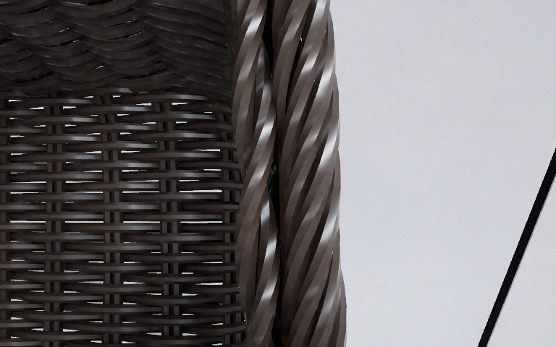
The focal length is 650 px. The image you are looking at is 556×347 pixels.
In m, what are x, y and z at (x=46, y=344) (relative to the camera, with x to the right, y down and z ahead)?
(-0.076, 0.056, 0.213)

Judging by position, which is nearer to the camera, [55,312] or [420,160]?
[55,312]

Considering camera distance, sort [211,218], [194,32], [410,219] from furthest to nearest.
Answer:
[410,219] > [211,218] > [194,32]

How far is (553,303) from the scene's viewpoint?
39.3cm

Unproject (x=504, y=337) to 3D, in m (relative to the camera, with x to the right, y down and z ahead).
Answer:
(0.146, 0.106, 0.418)

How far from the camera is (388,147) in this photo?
40.2cm

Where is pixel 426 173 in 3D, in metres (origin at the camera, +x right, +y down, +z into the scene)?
(0.091, 0.000, 0.397)

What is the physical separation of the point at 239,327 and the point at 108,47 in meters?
0.091

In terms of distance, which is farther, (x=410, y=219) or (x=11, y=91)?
(x=410, y=219)

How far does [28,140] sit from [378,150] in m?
0.238

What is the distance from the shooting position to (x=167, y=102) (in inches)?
8.22

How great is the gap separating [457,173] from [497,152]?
2.8 centimetres

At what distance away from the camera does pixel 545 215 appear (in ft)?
1.226

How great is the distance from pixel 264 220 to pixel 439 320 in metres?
0.364

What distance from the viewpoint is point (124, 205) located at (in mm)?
208

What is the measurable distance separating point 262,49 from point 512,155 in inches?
11.80

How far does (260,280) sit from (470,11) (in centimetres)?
29.1

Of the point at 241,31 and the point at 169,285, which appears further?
the point at 169,285

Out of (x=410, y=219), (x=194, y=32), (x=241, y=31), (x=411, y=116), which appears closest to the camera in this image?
(x=241, y=31)

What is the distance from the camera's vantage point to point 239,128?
100mm

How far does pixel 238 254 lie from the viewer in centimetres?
9.9

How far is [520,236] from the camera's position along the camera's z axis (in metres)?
0.386

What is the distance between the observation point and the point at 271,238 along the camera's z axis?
0.326 ft
